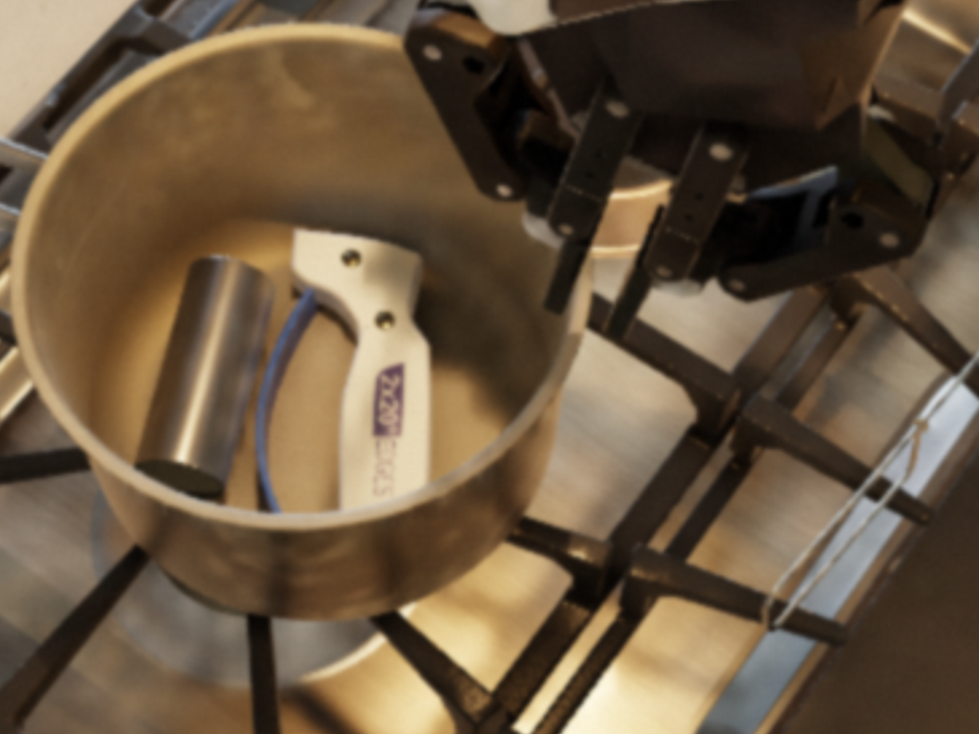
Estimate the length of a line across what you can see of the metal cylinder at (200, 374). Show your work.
Real size: about 3.1 cm
Endpoints: (161, 364), (252, 389)
Size in the image = sqrt((252 - 161)^2 + (389 - 364)^2) = 94 px
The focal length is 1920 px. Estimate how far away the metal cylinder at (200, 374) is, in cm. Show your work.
Depth = focal length * real size / size in the image = 1920 * 3.1 / 94 = 63.3 cm
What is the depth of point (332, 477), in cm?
65.5
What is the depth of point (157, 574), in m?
0.710
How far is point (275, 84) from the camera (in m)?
0.617
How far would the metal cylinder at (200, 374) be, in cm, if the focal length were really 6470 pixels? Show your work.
Depth = focal length * real size / size in the image = 6470 * 3.1 / 94 = 213.4 cm
